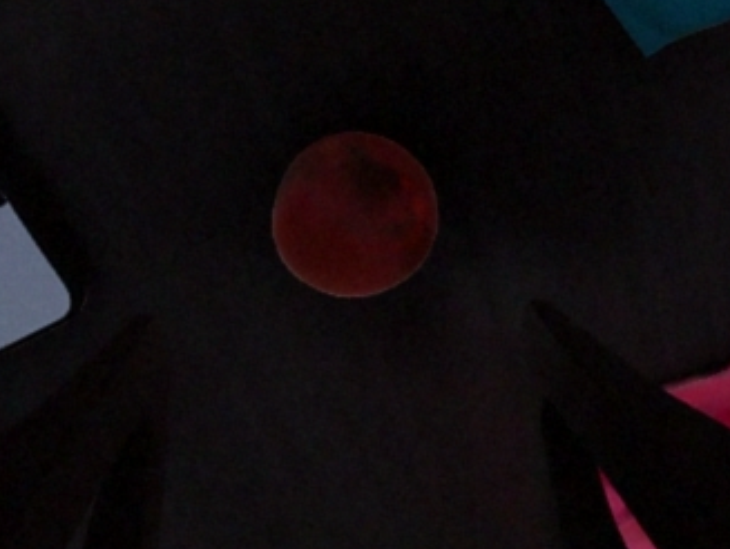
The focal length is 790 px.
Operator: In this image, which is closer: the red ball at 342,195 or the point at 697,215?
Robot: The red ball at 342,195 is nearer.
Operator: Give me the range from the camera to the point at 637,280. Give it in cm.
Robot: Estimated at 18.6 cm.
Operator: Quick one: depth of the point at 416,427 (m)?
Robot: About 0.201 m from the camera.
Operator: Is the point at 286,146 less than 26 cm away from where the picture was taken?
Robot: yes
